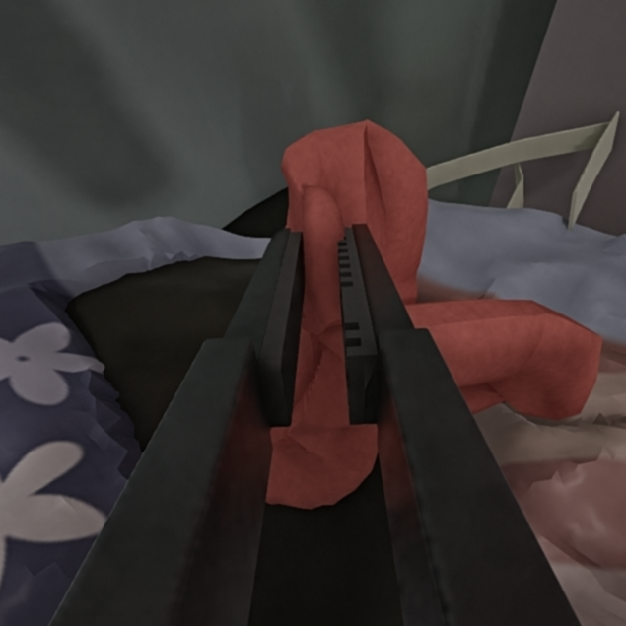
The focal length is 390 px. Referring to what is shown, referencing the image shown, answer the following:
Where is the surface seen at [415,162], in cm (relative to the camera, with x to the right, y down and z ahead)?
(3.0, -4.4, 11.4)

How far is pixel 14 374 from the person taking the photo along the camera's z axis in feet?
0.440

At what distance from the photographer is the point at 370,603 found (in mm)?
120

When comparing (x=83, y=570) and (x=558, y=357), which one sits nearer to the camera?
(x=83, y=570)

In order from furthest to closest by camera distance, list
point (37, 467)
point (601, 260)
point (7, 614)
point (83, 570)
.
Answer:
1. point (601, 260)
2. point (37, 467)
3. point (7, 614)
4. point (83, 570)

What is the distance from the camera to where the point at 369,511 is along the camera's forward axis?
0.140 m

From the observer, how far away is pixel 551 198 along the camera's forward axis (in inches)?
13.63

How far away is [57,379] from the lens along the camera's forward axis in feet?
0.461

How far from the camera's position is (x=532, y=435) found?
15.8 cm

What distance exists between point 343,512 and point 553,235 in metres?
0.200

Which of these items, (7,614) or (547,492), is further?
(547,492)

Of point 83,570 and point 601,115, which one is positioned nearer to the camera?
point 83,570

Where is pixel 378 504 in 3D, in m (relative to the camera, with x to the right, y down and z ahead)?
(0.025, 0.072, 0.142)

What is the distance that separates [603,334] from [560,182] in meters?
0.208

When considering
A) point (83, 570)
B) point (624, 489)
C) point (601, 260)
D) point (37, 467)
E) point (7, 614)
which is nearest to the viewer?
point (83, 570)

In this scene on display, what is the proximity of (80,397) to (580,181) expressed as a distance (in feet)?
0.873

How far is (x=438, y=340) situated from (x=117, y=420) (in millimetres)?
113

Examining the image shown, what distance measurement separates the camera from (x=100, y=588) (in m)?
0.023

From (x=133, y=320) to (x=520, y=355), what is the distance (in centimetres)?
16.1

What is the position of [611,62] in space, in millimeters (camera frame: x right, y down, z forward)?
(200, -167, 261)

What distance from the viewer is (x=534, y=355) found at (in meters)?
0.109

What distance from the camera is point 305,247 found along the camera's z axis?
89mm

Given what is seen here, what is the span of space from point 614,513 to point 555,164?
29.2 centimetres
